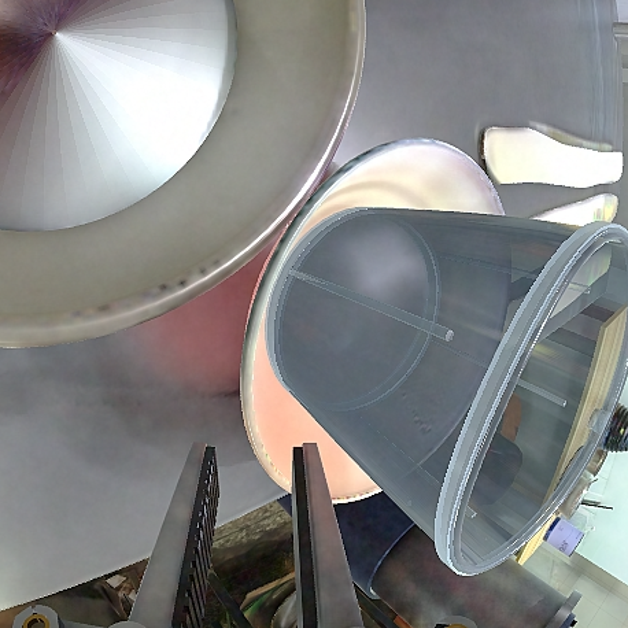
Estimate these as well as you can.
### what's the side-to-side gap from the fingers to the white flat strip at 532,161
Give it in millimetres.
right 282

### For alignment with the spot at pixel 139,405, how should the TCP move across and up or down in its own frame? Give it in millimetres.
left 73, down 42

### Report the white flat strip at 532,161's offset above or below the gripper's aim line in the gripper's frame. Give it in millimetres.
up 112

